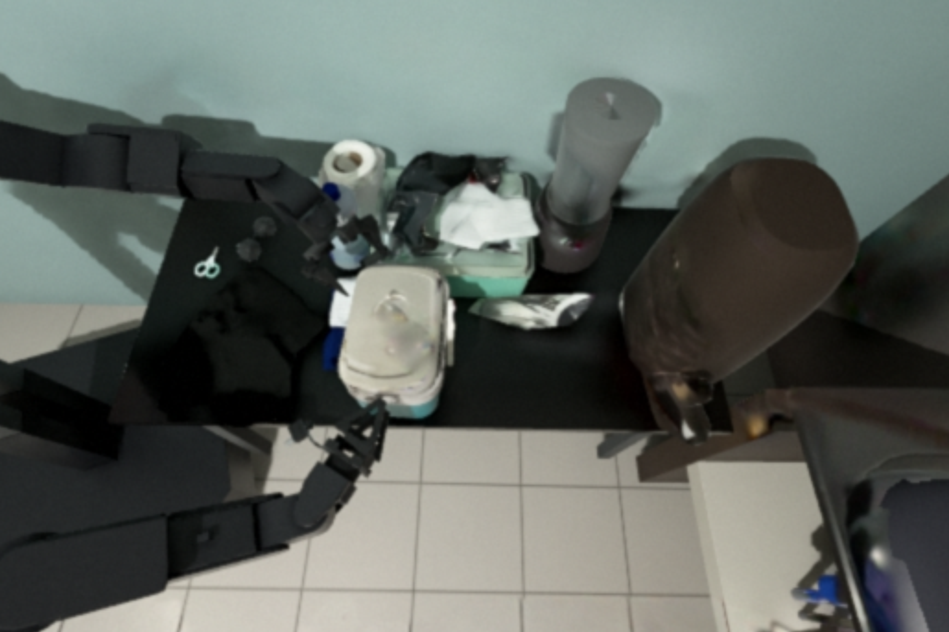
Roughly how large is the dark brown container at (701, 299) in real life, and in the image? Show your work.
Real span ≈ 48.8 cm
Edge pixels: (637, 370), (831, 176)
Span in the image = √((831 - 637)² + (370 - 176)²) = 274 px
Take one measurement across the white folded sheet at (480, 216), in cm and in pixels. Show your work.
Real span ≈ 18.9 cm
Edge pixels: (440, 216), (532, 216)
Span in the image = 532 - 440 = 92 px
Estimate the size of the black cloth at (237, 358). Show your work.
Real span ≈ 30.1 cm
Edge pixels: (212, 413), (275, 276)
Span in the image = √((275 - 212)² + (413 - 276)²) = 151 px
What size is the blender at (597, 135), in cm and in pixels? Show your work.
Real span ≈ 27.8 cm
Edge pixels: (558, 215), (624, 81)
Span in the image = √((624 - 558)² + (215 - 81)²) = 149 px
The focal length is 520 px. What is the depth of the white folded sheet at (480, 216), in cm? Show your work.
Depth = focal length · real span / span in the image = 520 · 18.9 / 92 = 106.8 cm
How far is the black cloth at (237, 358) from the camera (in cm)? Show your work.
Depth = focal length · real span / span in the image = 520 · 30.1 / 151 = 103.7 cm
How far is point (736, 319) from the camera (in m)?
0.80
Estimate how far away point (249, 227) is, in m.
1.20
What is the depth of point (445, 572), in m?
1.49
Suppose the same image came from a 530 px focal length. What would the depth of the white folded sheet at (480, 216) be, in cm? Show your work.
Depth = focal length · real span / span in the image = 530 · 18.9 / 92 = 108.9 cm
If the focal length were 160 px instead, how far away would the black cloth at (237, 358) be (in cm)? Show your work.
Depth = focal length · real span / span in the image = 160 · 30.1 / 151 = 31.9 cm
